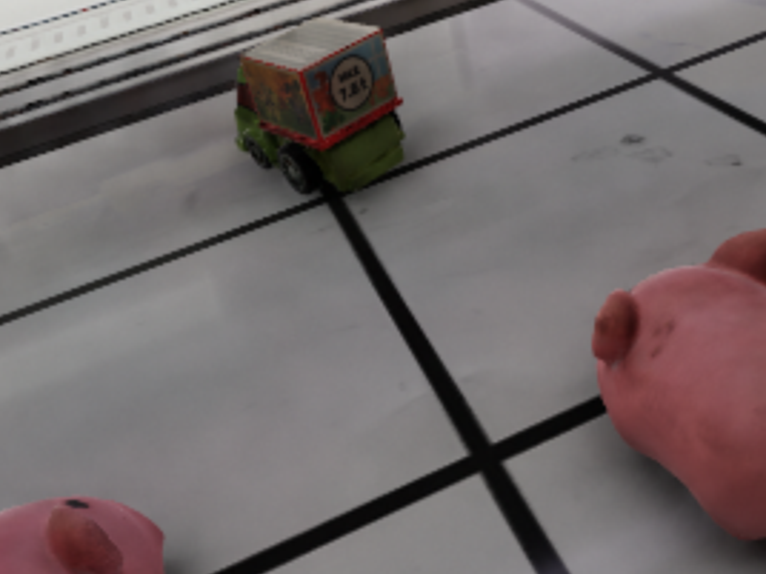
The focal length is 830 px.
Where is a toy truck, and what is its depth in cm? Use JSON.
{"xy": [330, 75], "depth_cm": 19.7}
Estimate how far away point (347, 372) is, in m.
0.16
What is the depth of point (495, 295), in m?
0.17
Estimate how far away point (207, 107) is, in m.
0.28
